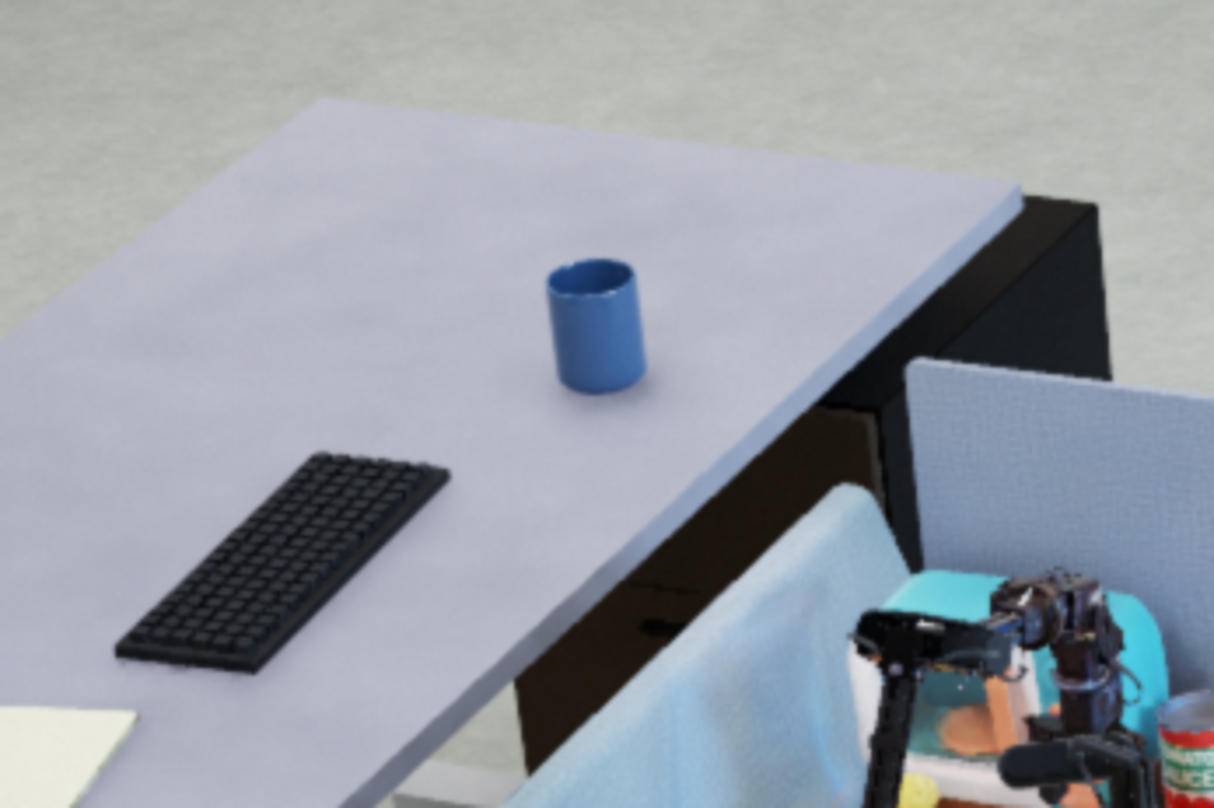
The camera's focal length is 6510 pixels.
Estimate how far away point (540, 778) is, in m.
4.857
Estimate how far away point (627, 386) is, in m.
5.641
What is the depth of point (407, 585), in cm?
535.5
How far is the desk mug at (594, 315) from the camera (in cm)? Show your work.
True span ≈ 12.4 cm
Endpoints: (588, 259), (604, 394)
Span in pixels = √((604 - 588)² + (394 - 259)²) = 136 px
Depth = focal length · true span / span in pixels = 6510 · 12.4 / 136 = 593.6 cm
